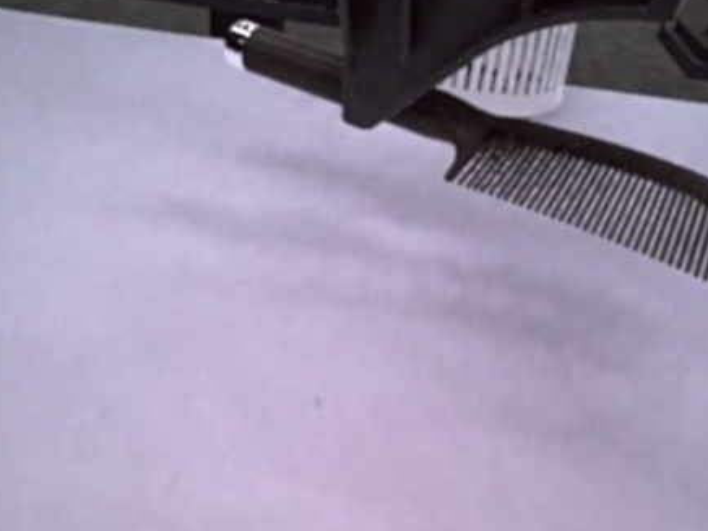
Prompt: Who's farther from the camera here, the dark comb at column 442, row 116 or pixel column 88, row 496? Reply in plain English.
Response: The dark comb at column 442, row 116 is deeper.

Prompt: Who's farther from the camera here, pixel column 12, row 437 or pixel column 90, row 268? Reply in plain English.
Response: Pixel column 90, row 268 is deeper.

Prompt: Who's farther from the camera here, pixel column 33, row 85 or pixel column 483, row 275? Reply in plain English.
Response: Pixel column 33, row 85 is deeper.

